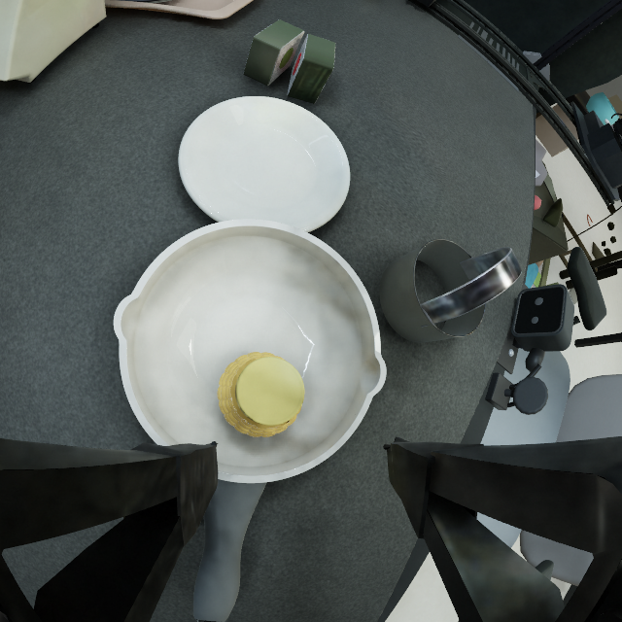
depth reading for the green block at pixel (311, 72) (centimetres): 16.8
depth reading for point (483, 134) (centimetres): 26.9
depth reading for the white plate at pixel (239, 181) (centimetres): 16.7
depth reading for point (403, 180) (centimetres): 21.2
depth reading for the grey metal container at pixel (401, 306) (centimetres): 16.8
